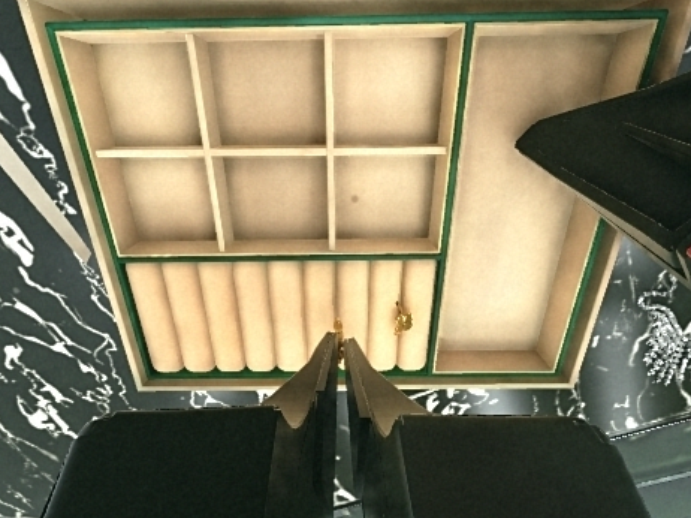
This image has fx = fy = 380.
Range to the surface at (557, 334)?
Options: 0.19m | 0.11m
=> 0.19m
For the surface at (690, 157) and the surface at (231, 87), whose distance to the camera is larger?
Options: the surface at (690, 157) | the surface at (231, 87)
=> the surface at (231, 87)
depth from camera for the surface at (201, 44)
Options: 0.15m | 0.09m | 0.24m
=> 0.15m
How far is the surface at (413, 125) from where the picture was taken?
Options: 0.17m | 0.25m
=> 0.17m
